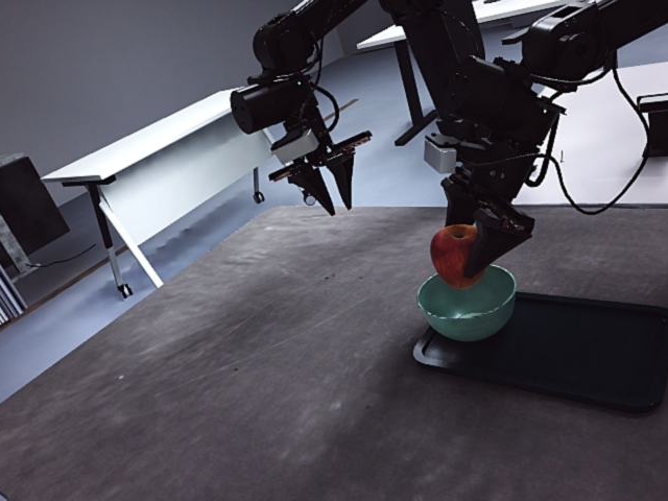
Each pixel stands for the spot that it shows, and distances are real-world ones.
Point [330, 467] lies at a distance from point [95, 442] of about 0.350 m.
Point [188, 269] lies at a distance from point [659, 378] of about 0.868 m.
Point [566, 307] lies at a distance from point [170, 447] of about 0.521 m.
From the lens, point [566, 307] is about 0.690 m away.
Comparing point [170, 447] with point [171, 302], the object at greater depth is point [171, 302].
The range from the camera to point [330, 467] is 0.582 m.
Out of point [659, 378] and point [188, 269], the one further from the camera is point [188, 269].
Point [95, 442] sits 0.734 m from the camera.
